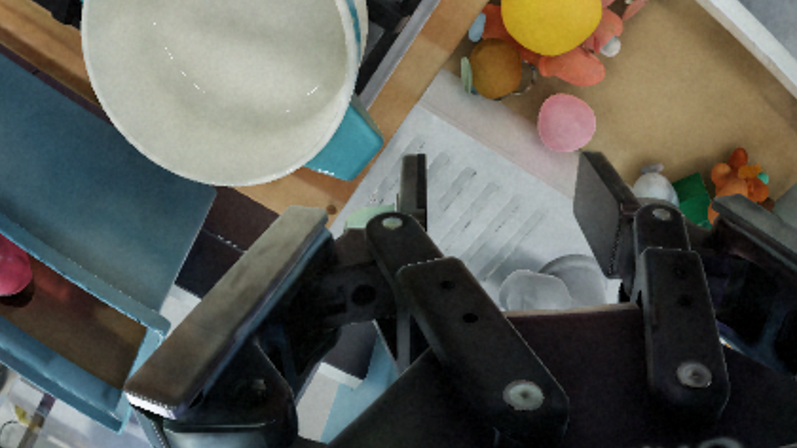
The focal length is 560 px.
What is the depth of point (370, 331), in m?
0.327
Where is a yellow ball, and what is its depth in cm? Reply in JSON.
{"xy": [549, 10], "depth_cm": 31.7}
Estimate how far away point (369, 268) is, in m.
0.115
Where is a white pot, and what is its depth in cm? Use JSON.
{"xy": [276, 10], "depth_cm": 25.9}
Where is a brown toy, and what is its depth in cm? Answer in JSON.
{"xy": [496, 59], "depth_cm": 36.3}
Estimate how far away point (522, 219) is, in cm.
35.1
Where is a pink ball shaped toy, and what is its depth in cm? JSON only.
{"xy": [574, 126], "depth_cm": 37.4}
